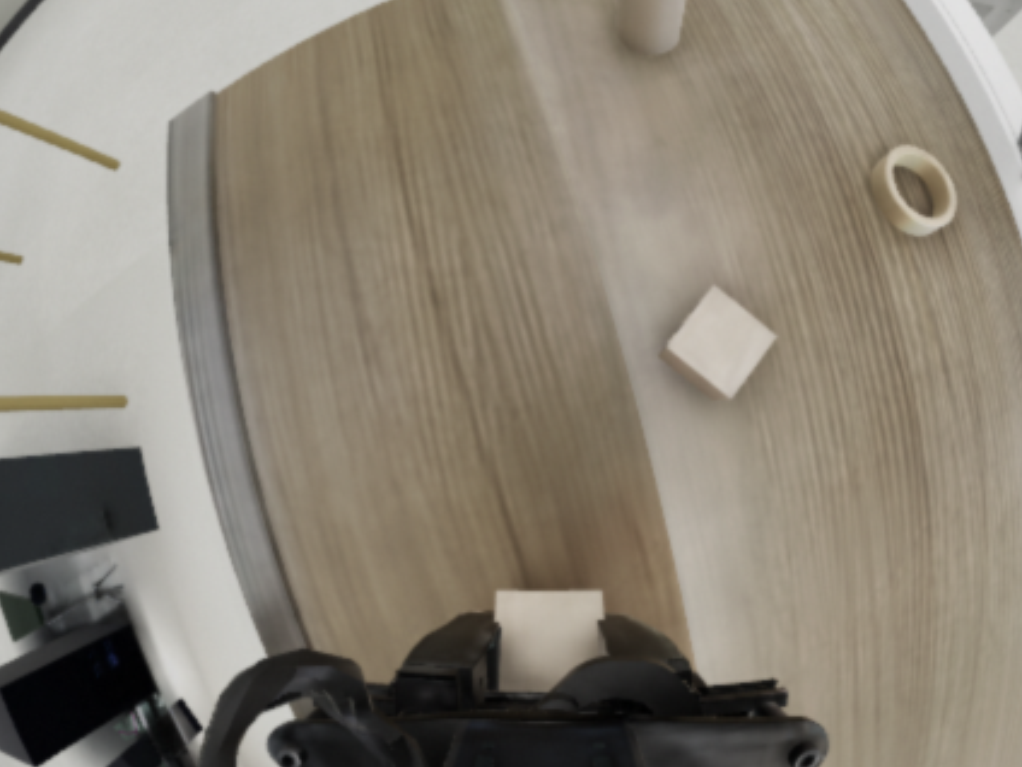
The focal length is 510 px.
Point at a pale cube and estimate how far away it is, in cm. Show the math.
Position in the image: (707, 350)
Endpoints: (684, 319), (749, 371)
Size in pixels = √((749 − 684)² + (371 − 319)²) = 83 px
Actual size ≈ 2.8 cm
Distance from the camera = focal length × actual size ÷ size in pixels = 510 × 2.8 ÷ 83 = 17.2 cm
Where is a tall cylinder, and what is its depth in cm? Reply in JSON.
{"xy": [652, 30], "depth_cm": 16.3}
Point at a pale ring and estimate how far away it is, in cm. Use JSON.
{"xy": [888, 206], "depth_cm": 17.1}
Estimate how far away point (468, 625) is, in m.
0.12
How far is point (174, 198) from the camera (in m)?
0.21
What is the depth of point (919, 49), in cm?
16.3
